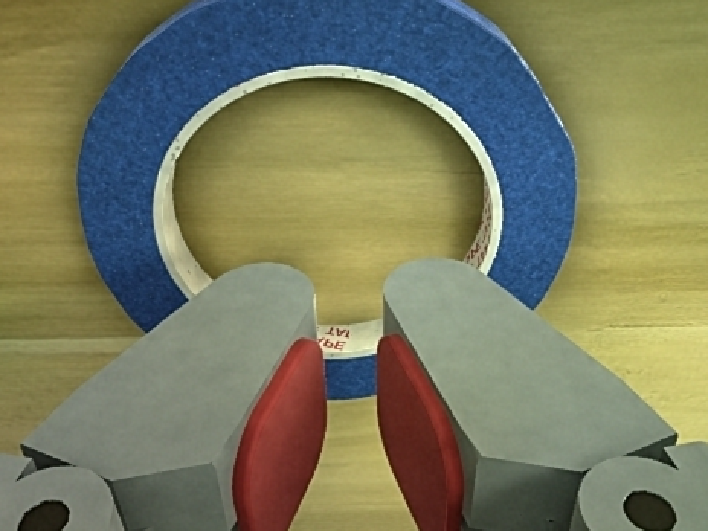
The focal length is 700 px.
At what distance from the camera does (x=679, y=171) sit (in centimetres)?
17.1

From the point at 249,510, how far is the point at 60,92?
0.349ft

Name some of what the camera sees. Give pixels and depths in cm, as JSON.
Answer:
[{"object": "blue tape roll", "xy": [157, 99], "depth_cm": 14.6}]

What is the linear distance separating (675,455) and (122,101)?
0.121 metres

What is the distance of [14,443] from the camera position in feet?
0.750

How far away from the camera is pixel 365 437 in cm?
22.8

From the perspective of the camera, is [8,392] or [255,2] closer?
[255,2]

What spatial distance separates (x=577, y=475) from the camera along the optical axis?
90mm

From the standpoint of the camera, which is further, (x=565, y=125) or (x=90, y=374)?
(x=90, y=374)

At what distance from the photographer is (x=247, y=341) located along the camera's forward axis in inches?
4.38

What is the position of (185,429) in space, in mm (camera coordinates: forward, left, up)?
(97, 23, -23)

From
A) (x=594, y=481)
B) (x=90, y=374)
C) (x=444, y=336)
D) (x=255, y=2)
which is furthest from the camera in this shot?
(x=90, y=374)

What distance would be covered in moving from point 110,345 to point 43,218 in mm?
45

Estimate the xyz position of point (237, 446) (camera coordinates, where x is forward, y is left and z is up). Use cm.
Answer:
(9.9, 1.6, -2.5)

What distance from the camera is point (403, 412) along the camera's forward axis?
11.3cm

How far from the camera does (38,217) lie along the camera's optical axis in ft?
0.581

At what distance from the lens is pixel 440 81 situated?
0.475 ft

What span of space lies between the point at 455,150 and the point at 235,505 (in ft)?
0.327
